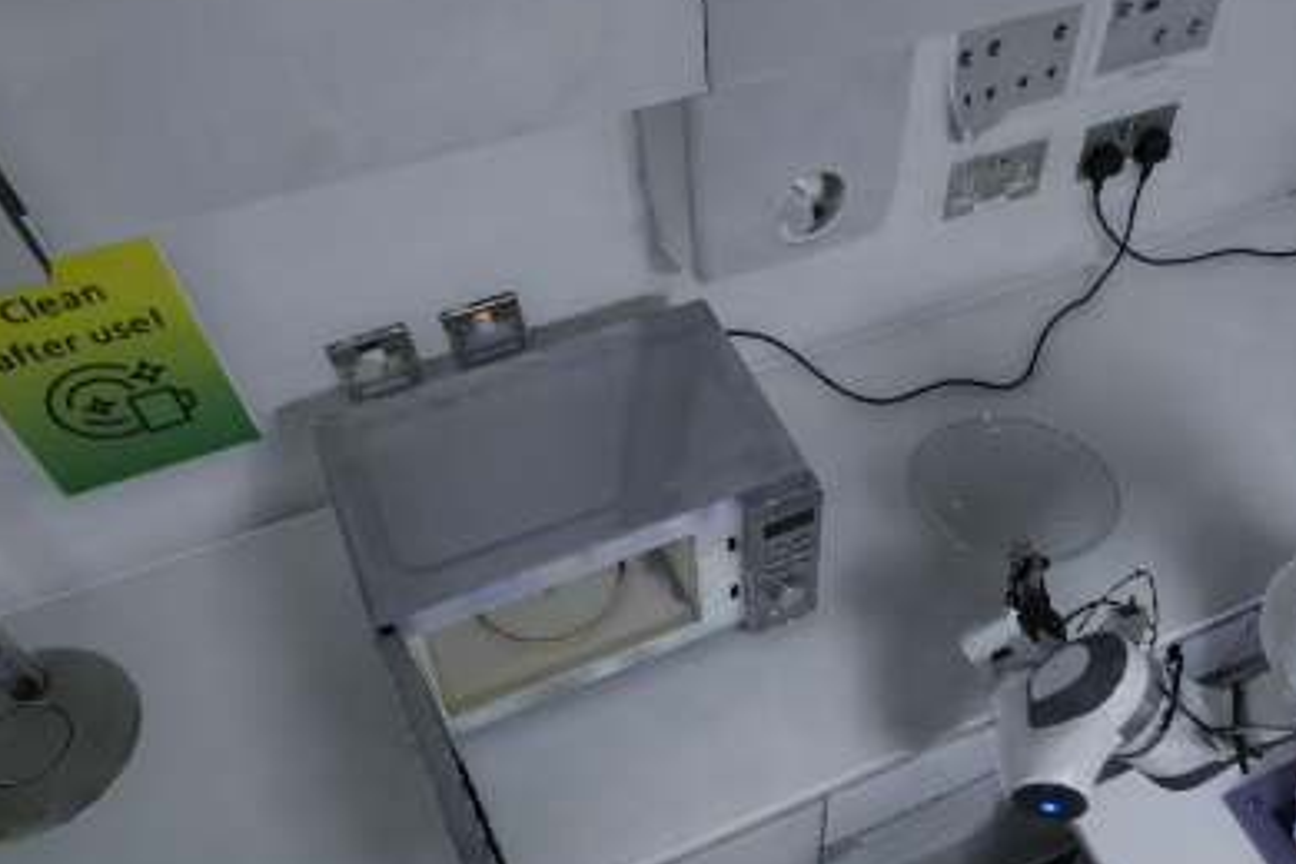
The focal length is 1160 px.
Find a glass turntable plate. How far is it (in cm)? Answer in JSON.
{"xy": [981, 476], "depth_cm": 138.6}
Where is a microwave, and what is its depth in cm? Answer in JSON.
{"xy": [536, 549], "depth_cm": 107.5}
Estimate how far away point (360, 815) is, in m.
1.186
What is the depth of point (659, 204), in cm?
122.7
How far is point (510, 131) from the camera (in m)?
0.808
